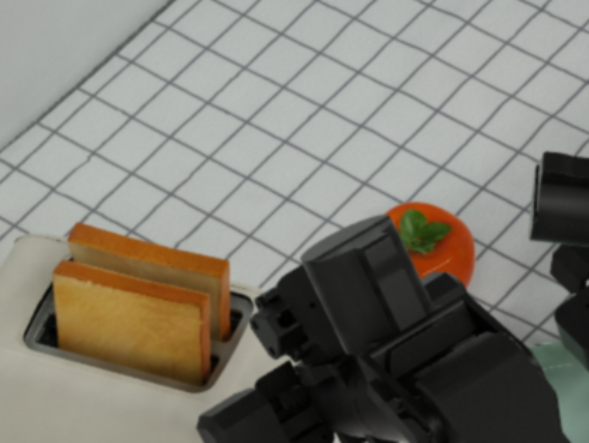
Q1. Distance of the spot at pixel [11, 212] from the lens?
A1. about 2.63 m

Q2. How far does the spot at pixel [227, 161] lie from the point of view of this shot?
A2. about 2.65 m

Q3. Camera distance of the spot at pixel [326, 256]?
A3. about 1.91 m

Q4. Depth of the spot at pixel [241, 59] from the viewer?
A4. about 2.72 m

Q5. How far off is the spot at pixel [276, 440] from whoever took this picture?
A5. about 1.99 m

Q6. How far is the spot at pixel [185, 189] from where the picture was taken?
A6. about 2.63 m

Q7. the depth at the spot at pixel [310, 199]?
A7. about 2.61 m

